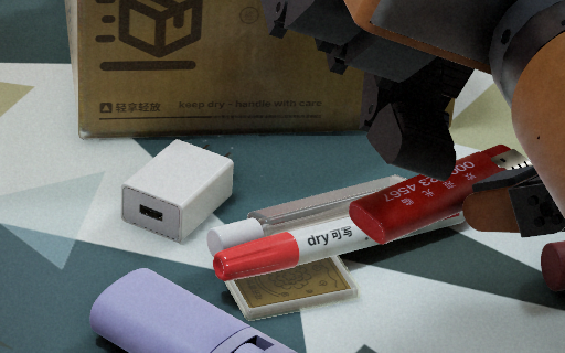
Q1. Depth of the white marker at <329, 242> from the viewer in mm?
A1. 778 millimetres

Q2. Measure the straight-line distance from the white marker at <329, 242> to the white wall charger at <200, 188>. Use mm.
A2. 70 millimetres

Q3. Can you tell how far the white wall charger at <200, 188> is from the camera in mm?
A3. 802 millimetres

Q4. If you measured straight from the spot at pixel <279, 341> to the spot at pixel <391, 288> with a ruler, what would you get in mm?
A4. 67 millimetres

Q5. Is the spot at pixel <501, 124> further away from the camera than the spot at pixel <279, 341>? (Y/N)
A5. Y

